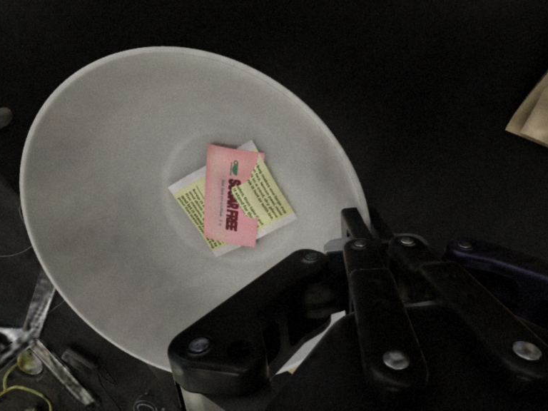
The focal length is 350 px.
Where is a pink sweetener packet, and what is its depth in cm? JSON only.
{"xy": [220, 227], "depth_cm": 22.0}
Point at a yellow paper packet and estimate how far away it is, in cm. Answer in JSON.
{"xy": [263, 204], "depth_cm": 21.2}
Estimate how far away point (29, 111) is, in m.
0.237
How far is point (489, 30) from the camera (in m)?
0.190
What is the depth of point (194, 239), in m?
0.233
